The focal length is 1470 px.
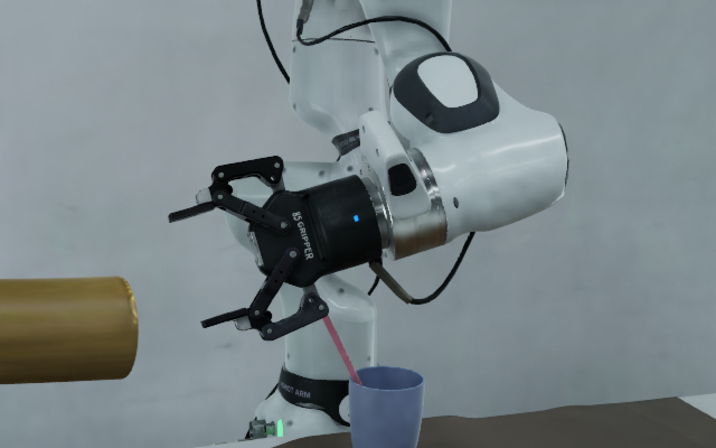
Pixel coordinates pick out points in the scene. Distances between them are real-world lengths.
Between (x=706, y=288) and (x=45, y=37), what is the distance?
1.194 m

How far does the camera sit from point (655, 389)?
2.516m

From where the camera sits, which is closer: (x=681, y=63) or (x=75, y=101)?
(x=75, y=101)

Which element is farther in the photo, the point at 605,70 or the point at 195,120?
the point at 605,70

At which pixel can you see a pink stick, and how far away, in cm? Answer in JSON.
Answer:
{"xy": [345, 355], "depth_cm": 148.0}

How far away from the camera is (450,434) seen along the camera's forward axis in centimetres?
165.3

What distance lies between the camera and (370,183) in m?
1.233

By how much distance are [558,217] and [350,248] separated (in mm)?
1211

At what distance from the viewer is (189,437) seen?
7.307ft

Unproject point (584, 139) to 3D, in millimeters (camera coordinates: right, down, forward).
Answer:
(365, -136, 2367)

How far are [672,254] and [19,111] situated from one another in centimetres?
111.1

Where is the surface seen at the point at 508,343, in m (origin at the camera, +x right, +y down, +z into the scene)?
(0.245, 0.194, 2.393)

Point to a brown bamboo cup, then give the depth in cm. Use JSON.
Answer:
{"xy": [52, 346], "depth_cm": 108.6}

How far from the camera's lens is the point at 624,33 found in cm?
235.4

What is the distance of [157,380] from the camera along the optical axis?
86.22 inches

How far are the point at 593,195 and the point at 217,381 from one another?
68.3 centimetres

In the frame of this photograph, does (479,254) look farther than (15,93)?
Yes

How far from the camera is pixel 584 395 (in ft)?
8.094

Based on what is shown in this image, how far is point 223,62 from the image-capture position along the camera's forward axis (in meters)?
2.127
